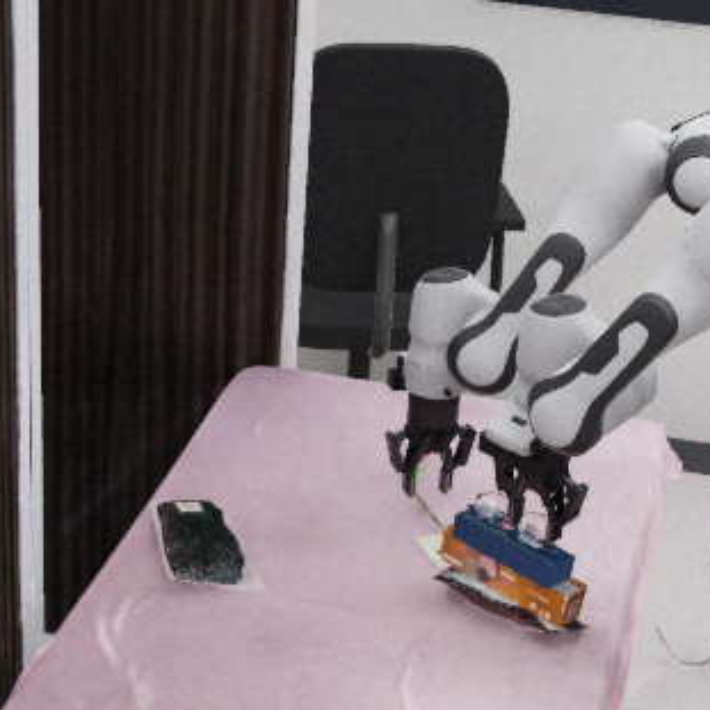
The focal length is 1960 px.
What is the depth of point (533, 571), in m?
2.56
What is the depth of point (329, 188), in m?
4.04
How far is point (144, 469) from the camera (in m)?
3.52
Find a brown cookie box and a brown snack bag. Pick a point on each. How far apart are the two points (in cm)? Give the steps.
Brown cookie box: pixel (553, 603), depth ≈ 255.8 cm
Brown snack bag: pixel (478, 599), depth ≈ 263.3 cm
Difference across the image ≈ 9.3 cm
Depth difference = 263.3 - 255.8 = 7.5 cm
Distance = √(difference across the image² + depth difference²) = √(9.3² + 7.5²) = 11.9 cm
